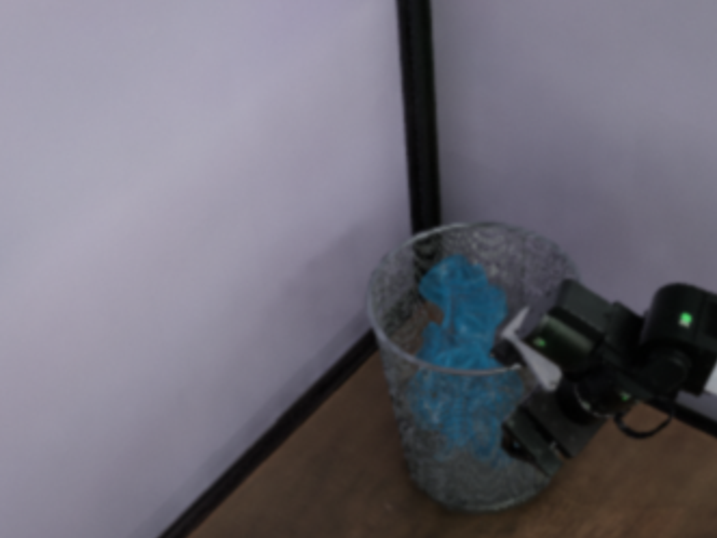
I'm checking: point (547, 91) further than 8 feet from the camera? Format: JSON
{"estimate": false}
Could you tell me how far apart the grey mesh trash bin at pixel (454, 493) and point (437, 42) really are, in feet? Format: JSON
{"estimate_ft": 1.7}
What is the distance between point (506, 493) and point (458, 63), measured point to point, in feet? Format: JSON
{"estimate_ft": 1.7}
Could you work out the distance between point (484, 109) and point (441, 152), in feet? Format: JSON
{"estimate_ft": 0.4}
